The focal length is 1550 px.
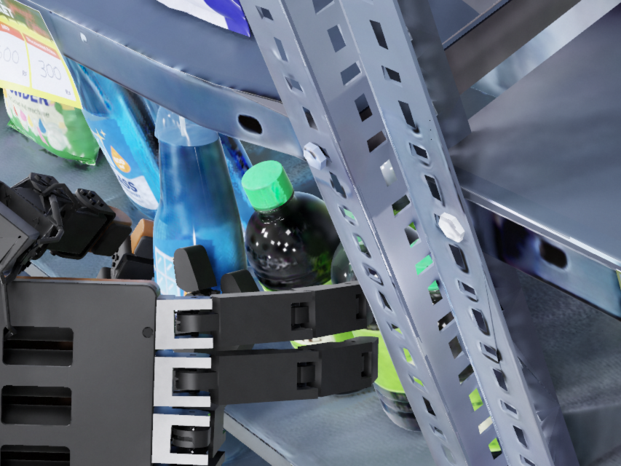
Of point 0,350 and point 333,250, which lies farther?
point 333,250

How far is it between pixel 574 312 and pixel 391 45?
579 mm

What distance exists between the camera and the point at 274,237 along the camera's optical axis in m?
1.064

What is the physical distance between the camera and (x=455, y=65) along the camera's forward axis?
743 mm

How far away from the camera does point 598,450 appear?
1027 mm

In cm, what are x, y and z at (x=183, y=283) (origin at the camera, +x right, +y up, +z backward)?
(-9.1, -3.6, -111.4)

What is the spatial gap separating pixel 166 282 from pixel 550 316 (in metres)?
0.288

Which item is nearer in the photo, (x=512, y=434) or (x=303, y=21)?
(x=303, y=21)

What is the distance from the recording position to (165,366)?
0.780 m

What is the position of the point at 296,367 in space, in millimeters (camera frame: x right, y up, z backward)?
(-7, -70, -808)

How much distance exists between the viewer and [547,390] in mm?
764

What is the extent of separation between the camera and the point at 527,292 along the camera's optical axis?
1.168 meters

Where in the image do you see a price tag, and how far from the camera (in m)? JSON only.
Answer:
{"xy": [29, 60], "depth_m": 0.970}

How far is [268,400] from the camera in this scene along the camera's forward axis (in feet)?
2.627

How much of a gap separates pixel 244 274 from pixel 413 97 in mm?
550

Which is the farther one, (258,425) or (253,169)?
(258,425)

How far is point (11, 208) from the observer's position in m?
0.807

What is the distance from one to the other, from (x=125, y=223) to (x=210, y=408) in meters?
0.150
